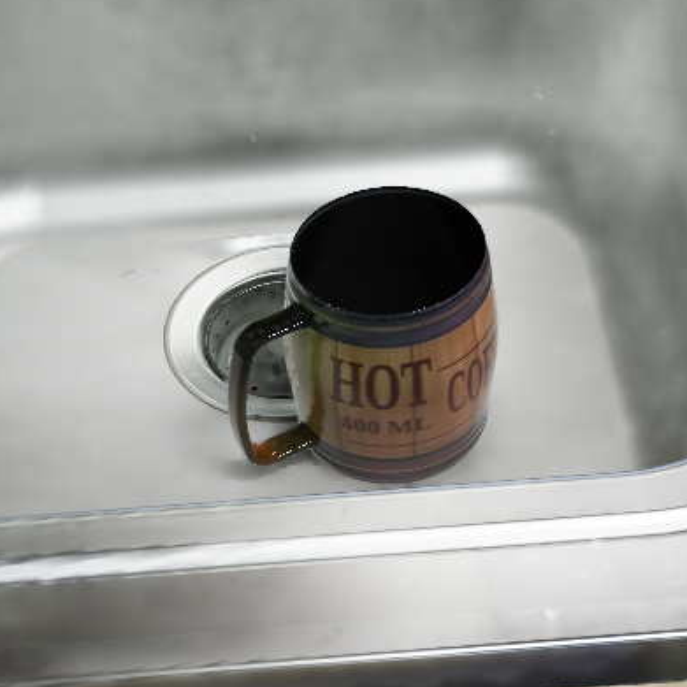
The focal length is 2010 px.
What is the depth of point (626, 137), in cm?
101.3
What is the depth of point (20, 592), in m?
0.69
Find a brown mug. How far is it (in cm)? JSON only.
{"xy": [390, 311], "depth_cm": 96.0}
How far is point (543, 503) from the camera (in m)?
0.71
